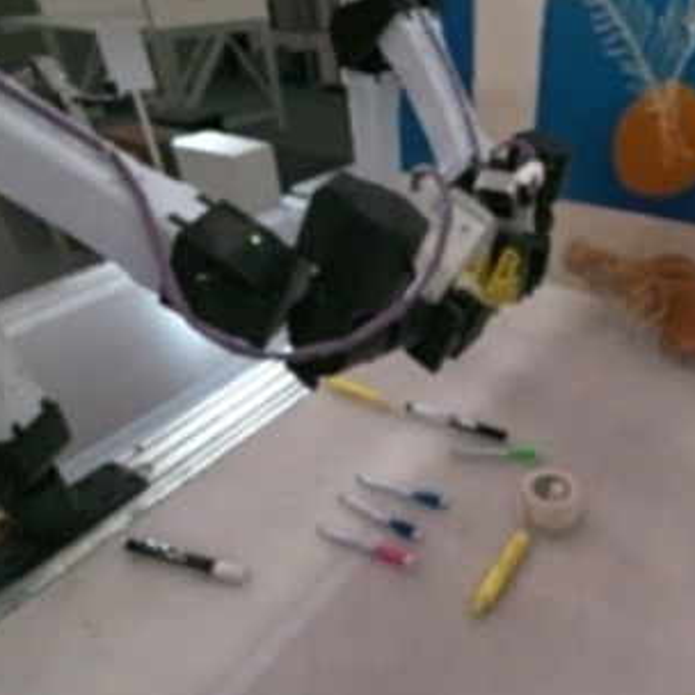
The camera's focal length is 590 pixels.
Find the distance between the tape roll near [545, 515] and the camera. Roughly is fine.
Answer:
Approximately 0.58 meters
How far away does the spot at [163, 529] sit from the point where this was shot? Roughly is fine.
Answer:
Approximately 0.67 meters
How far is the spot at [545, 357] away from the tape roll near [545, 515]? Roughly is fine.
Answer:
Approximately 0.38 meters
